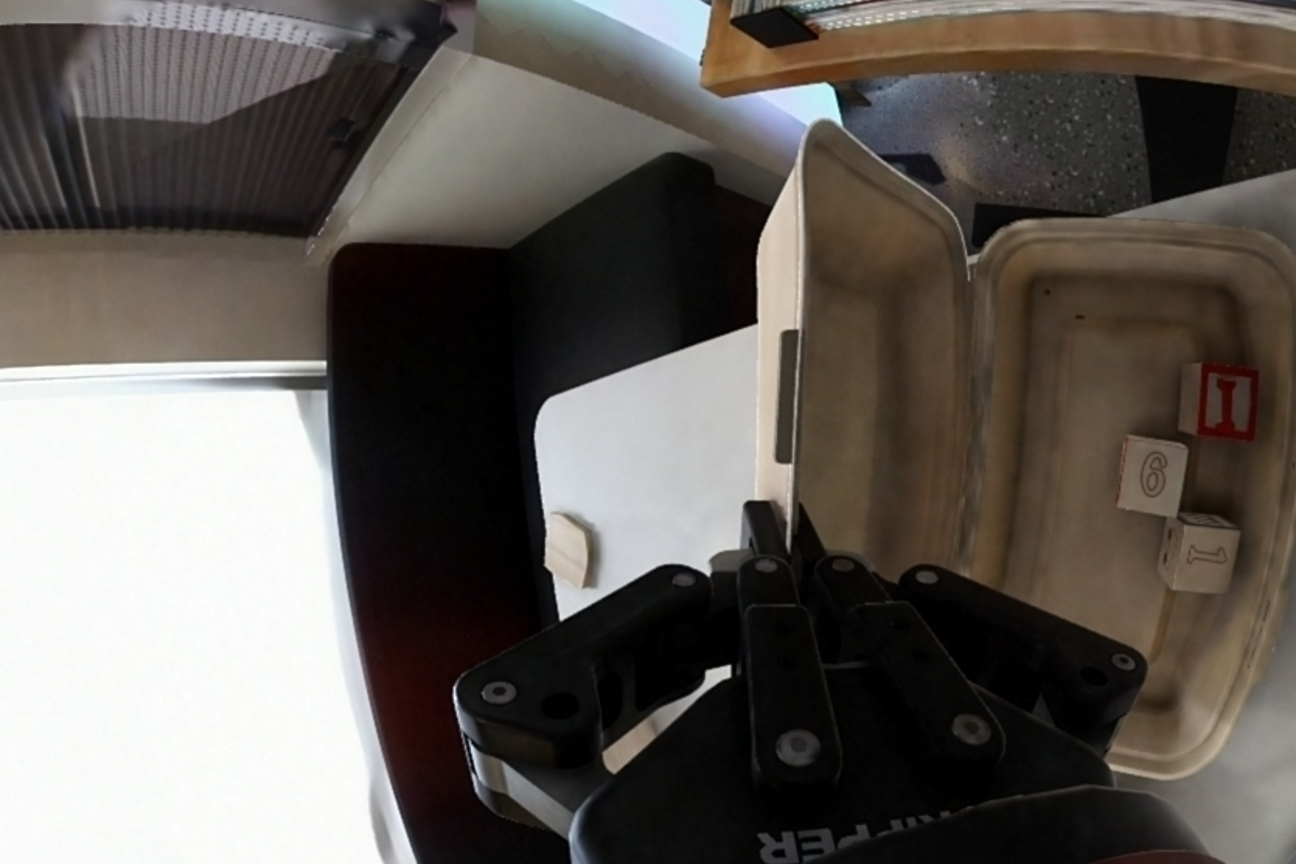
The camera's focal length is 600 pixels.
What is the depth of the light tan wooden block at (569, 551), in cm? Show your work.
Real span: about 6.8 cm
Edges: (569, 514), (569, 584)
Span in the image = 584 - 514 = 70 px
Depth = focal length * real span / span in the image = 600 * 6.8 / 70 = 58.3 cm
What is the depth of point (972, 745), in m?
0.067
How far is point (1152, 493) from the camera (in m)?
0.195
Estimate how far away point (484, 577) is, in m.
1.043
